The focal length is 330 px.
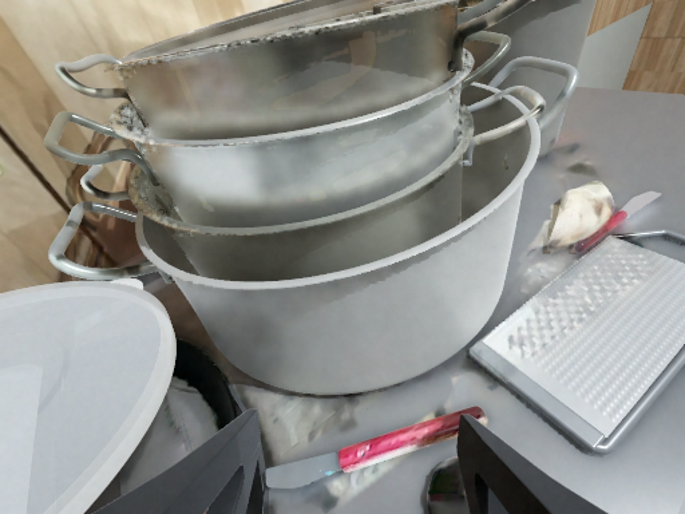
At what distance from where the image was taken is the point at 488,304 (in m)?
0.289

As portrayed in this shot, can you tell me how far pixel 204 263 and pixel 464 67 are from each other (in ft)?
0.788

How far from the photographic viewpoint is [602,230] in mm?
372

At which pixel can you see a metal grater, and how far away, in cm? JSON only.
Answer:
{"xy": [605, 346], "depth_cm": 27.5}

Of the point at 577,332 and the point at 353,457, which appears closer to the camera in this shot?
the point at 353,457

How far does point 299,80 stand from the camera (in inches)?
6.88

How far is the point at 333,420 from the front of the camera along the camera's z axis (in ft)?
0.901

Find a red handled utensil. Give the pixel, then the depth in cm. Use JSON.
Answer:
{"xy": [439, 430], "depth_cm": 24.2}

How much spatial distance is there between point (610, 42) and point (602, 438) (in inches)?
61.98

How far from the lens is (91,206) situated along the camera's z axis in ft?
1.103

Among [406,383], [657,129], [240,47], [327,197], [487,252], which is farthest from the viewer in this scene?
[657,129]

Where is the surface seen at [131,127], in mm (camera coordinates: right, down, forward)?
(-171, -105, 266)

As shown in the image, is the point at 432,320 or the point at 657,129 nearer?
the point at 432,320

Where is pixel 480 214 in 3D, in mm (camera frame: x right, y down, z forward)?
(85, -26, 200)

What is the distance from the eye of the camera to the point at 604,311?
300 mm

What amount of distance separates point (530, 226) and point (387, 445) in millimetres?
324

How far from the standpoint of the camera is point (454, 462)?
226 mm

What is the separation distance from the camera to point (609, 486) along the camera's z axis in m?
0.213

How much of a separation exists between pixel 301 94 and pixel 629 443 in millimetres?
317
